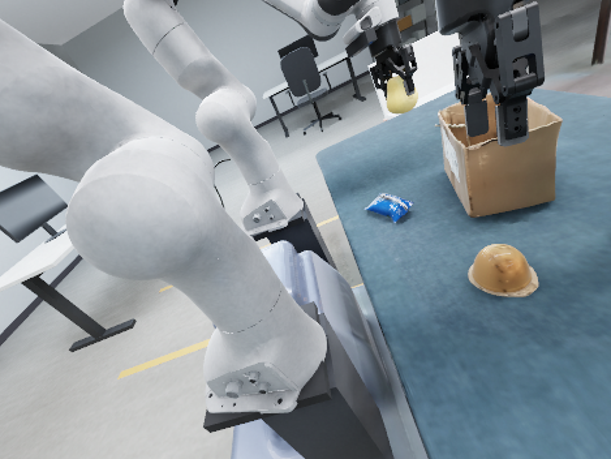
**Distance of the yellow pear at (400, 98) relative to the surface at (450, 204)?**
approximately 11.4 inches

**closest to cam between the surface at (551, 367) and the yellow pear at (400, 98)?**
the surface at (551, 367)

**What's the length of the vector from the blue snack pack at (383, 201) to the surface at (551, 367)?**
approximately 16.4 inches

**Based on this photo, what's the distance between the surface at (424, 428) and the surface at (585, 428)?**
approximately 5.9 inches

**What's the distance from my viewpoint to the surface at (528, 305)?**
approximately 15.8 inches

**From this vantage point, how far off is the blue snack pack at (383, 201)?**
approximately 26.5 inches

**Please determine whether the surface at (585, 428) is closer to the camera than the surface at (450, 204). Reply YES or NO.**
YES

